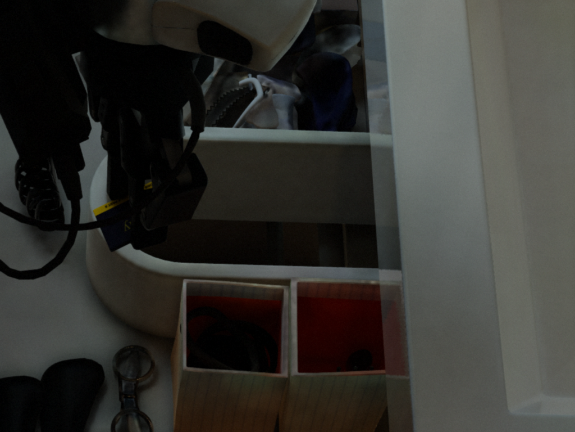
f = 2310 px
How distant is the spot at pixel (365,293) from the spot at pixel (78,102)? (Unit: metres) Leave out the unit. 0.32
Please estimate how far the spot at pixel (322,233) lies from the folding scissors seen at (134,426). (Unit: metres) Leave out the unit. 0.25
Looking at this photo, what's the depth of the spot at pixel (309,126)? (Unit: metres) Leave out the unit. 1.58
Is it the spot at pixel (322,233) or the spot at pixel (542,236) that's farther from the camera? spot at pixel (322,233)
